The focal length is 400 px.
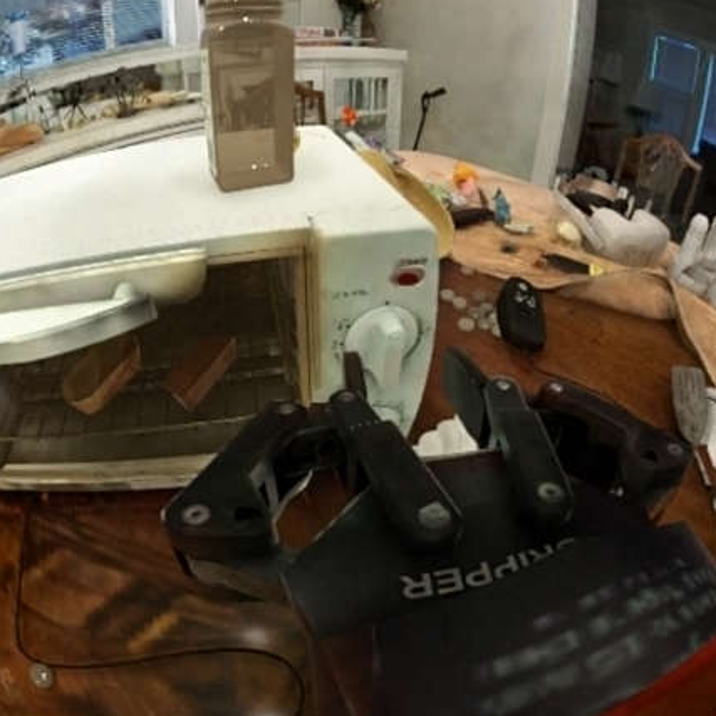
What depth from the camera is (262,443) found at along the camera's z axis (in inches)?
3.93

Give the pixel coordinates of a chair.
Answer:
[664,146]

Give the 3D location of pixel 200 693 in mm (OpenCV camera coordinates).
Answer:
(-89, 210, 168)

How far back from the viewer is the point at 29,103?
0.902 metres

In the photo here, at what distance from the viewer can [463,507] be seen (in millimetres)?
81

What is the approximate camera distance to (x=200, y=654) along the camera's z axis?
7.37 inches

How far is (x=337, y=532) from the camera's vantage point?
78 mm

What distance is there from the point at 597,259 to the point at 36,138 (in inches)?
69.77

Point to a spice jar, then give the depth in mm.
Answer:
[242, 86], 145 mm

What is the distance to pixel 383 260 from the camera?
0.169 metres

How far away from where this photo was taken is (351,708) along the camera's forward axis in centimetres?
3.7

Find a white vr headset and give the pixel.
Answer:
[622,243]

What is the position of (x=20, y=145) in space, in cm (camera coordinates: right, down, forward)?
(-126.6, -75.4, 93.0)

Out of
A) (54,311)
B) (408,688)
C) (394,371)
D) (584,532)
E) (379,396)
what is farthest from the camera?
(379,396)

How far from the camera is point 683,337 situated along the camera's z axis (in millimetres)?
405

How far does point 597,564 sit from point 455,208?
0.711m

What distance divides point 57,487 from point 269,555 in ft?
0.850

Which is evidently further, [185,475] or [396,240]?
[185,475]

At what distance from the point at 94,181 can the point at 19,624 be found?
0.325 metres

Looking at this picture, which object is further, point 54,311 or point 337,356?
point 337,356
